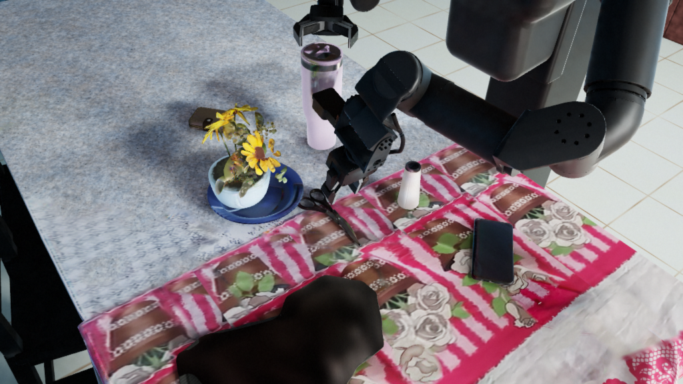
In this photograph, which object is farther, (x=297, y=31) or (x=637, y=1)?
(x=297, y=31)

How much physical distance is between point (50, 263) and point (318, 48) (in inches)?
33.61

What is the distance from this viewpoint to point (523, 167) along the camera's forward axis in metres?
0.72

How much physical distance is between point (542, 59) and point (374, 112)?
437 millimetres

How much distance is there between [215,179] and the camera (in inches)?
43.90

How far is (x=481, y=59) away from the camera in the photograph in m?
1.06

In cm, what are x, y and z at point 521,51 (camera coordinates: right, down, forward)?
(32.4, -25.5, 101.2)

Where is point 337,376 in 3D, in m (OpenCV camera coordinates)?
(-0.007, 0.290, 0.882)

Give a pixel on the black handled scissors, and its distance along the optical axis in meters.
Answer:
(339, 221), 1.143 meters

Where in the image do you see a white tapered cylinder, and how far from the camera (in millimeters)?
(411, 201), 1161 millimeters

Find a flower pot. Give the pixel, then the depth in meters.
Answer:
(244, 175), 1.115 meters

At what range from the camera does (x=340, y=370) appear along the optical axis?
88.9cm

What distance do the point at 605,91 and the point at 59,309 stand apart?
1.21m

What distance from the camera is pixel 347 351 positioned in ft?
2.99

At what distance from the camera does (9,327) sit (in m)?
1.18

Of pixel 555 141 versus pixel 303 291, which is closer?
pixel 555 141

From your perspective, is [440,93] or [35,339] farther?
[35,339]

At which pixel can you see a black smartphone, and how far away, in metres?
(486,248), 1.092 metres

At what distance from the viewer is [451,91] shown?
0.82 m

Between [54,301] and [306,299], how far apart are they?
0.69m

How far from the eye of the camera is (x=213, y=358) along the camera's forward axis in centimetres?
89.5
